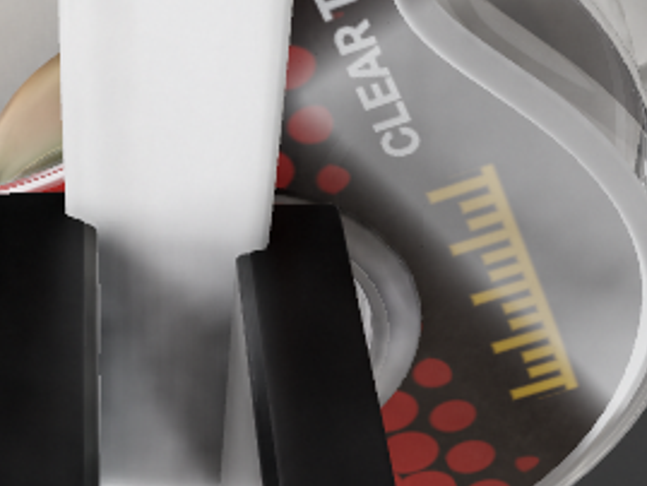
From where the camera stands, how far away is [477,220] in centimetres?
11.6

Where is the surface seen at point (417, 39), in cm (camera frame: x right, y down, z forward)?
(0.6, -1.4, 10.5)

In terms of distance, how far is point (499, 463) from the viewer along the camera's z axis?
13.4cm

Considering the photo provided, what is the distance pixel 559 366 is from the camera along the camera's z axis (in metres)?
0.127

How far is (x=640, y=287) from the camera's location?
0.122 m

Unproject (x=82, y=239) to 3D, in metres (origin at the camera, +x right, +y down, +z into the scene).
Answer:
(-0.015, 0.000, 0.093)

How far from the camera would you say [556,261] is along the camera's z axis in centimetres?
11.9

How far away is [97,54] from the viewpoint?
8.8 centimetres

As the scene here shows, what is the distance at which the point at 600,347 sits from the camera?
0.126m

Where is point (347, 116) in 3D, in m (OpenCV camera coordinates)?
(0.002, -0.009, 0.108)

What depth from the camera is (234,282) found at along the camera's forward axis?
9.6 centimetres

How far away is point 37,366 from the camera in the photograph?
0.277 feet
